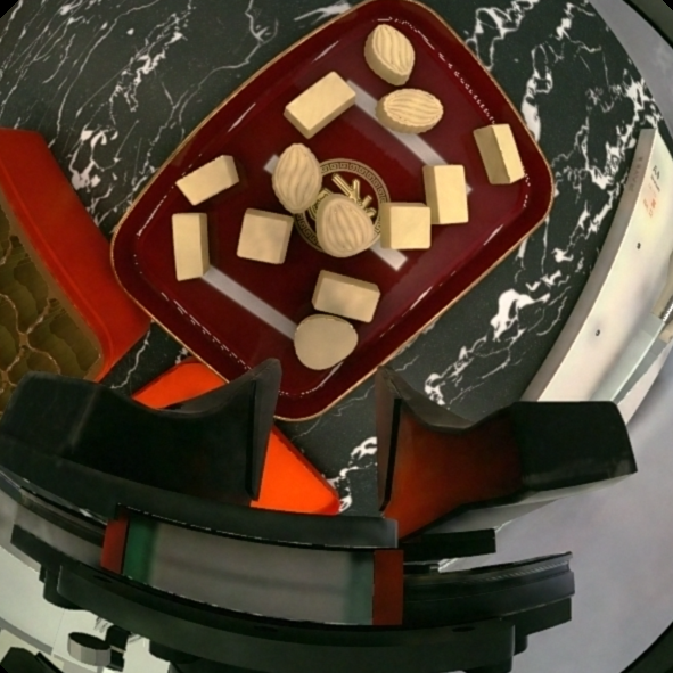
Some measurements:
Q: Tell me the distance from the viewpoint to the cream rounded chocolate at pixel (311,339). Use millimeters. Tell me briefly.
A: I'd say 184 mm.
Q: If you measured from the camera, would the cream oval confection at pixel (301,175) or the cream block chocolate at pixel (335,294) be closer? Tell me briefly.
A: That's the cream oval confection.
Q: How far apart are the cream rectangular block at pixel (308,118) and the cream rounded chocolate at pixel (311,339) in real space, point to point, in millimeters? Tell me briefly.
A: It's about 120 mm.
